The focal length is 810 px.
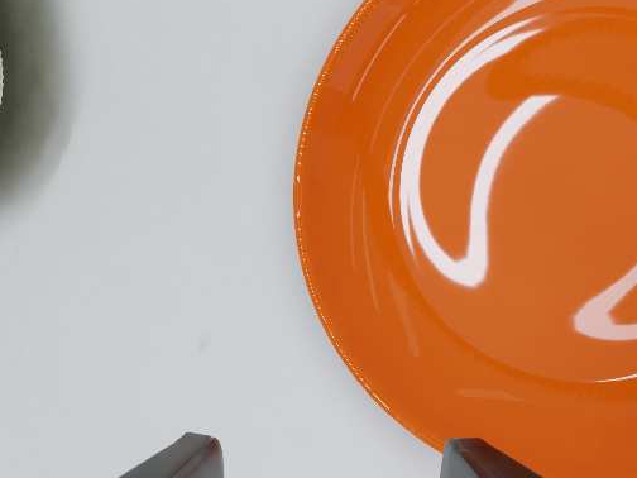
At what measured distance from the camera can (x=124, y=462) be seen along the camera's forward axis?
284mm

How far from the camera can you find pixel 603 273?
8.17 inches

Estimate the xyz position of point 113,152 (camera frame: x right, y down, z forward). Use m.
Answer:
(-0.074, -0.031, 0.293)

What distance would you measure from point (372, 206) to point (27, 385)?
0.514ft

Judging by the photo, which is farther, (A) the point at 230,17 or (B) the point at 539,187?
(A) the point at 230,17

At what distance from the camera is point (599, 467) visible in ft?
0.643

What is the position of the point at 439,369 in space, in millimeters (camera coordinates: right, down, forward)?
(33, 36, 223)

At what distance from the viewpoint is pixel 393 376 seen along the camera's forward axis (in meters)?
0.223

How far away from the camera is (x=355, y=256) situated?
235 mm

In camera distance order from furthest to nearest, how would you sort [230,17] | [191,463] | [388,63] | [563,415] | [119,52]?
[119,52] → [230,17] → [388,63] → [563,415] → [191,463]

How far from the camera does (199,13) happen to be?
279mm

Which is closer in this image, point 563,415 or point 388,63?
point 563,415

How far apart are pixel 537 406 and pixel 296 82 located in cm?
12.4

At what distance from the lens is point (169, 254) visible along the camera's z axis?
0.917 ft

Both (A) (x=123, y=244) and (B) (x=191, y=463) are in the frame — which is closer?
(B) (x=191, y=463)

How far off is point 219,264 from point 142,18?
94mm

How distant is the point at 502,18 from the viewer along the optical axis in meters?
0.223

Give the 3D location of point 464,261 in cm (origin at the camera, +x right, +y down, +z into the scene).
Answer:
(4.1, 0.6, 22.5)

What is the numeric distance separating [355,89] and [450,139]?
0.031 m

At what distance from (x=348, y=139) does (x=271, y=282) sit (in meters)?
0.054

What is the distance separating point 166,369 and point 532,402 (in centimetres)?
12.6

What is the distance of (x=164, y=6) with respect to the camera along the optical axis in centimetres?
28.5

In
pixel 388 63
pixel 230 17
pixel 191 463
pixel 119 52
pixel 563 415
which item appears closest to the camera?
pixel 191 463
